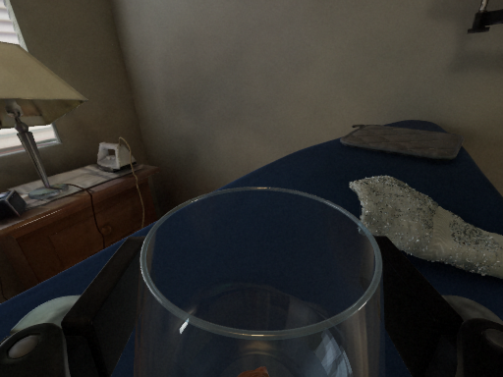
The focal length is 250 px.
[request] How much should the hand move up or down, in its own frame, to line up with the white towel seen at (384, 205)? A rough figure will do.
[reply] down 4cm
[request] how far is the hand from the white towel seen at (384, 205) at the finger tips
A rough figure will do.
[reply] approx 17cm
